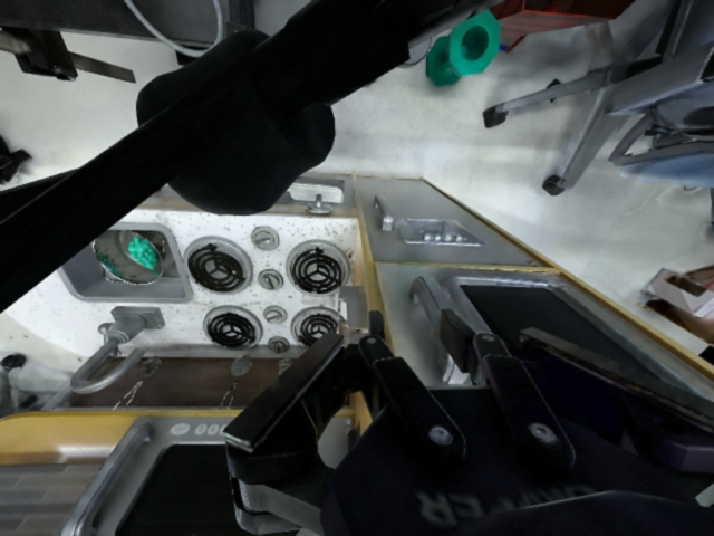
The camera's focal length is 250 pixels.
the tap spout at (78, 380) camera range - 42.3 centimetres
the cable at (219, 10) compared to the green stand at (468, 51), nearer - the cable
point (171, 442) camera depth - 34.1 centimetres
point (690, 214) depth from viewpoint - 112.9 centimetres
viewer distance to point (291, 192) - 58.8 centimetres
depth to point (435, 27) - 1.8 centimetres
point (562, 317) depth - 25.4 centimetres
